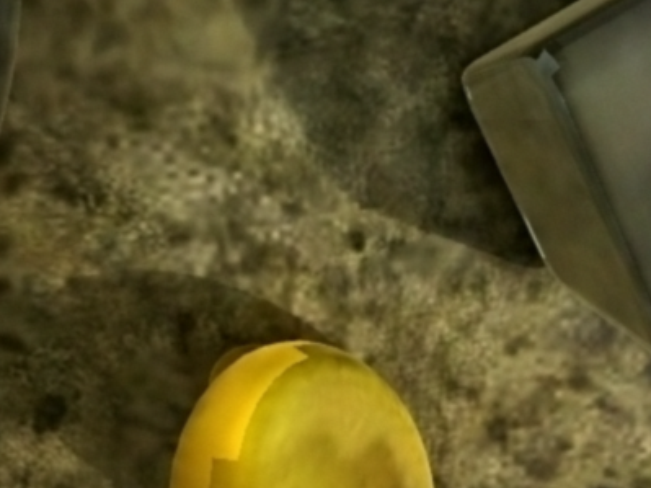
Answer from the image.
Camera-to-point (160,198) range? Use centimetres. 13.9 centimeters
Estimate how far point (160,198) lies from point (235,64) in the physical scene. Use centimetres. 3.4 centimeters
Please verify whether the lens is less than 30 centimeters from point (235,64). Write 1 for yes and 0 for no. 1
